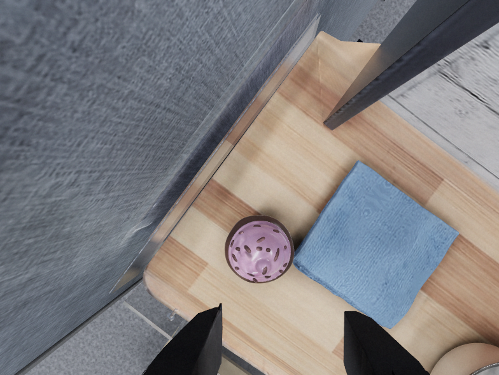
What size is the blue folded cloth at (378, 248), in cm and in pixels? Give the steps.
Physical size: about 10.7 cm
Edge pixels: (322, 211), (426, 280)
Size in pixels = sqrt((426 - 322)^2 + (280 - 211)^2) = 125 px
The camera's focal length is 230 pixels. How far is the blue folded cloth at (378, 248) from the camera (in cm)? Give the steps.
Distance from the camera = focal length * physical size / size in pixels = 230 * 10.7 / 125 = 19.7 cm
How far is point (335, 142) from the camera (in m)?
0.198
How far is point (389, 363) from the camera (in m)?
0.070
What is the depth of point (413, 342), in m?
0.202
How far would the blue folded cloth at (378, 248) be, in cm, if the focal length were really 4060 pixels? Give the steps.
Distance from the camera = focal length * physical size / size in pixels = 4060 * 10.7 / 125 = 347.5 cm
